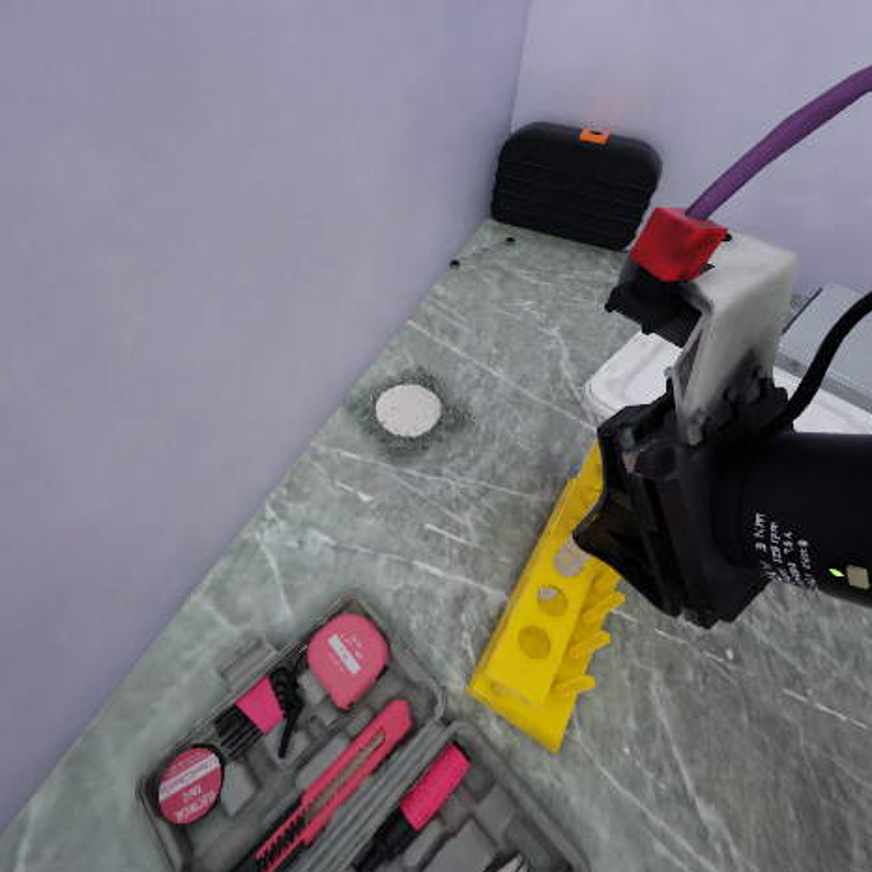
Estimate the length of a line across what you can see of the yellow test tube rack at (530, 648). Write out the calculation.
Actual span ≈ 8.3 cm
Edge pixels: (524, 570), (608, 611)
Span in the image = √((608 - 524)² + (611 - 570)²) = 93 px
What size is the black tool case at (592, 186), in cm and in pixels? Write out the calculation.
Actual span ≈ 24.3 cm
Edge pixels: (497, 162), (650, 201)
Span in the image = √((650 - 497)² + (201 - 162)²) = 158 px
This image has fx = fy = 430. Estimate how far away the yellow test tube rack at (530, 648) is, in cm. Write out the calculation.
Distance = focal length × actual span / span in the image = 430 × 8.3 / 93 = 38.4 cm
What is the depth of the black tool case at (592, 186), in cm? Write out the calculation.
Distance = focal length × actual span / span in the image = 430 × 24.3 / 158 = 66.1 cm
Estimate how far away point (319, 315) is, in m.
0.409
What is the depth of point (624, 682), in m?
0.354
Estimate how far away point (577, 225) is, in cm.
70.5
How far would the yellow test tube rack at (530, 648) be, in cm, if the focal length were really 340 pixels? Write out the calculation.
Distance = focal length × actual span / span in the image = 340 × 8.3 / 93 = 30.3 cm
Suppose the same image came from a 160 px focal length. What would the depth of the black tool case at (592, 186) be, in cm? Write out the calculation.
Distance = focal length × actual span / span in the image = 160 × 24.3 / 158 = 24.6 cm
